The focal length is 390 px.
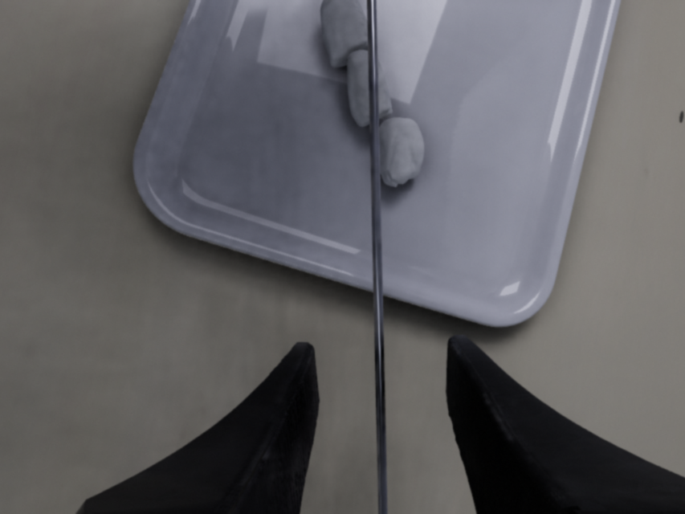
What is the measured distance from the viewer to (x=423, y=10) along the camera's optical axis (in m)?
0.185

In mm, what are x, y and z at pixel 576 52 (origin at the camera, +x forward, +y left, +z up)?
(197, -122, 107)

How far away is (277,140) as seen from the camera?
6.82 inches

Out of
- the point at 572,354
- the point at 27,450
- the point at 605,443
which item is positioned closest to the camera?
the point at 605,443

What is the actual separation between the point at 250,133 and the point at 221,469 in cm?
14.2

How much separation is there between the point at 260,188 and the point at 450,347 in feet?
0.354

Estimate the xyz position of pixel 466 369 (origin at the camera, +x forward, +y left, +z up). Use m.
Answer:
(0.092, -0.030, -0.027)

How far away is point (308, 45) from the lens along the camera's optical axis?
17.7 centimetres

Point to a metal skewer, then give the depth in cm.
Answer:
(370, 22), 10.3 cm

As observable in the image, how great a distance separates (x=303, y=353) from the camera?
0.108m

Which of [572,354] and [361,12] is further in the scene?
[572,354]

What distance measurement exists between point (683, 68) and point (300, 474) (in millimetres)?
288

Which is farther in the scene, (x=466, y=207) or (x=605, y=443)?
(x=466, y=207)

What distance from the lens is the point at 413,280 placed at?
175 mm

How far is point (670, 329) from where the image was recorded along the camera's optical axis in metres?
0.202

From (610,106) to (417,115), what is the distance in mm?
115

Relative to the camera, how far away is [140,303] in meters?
0.167

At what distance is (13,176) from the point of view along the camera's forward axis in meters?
0.164
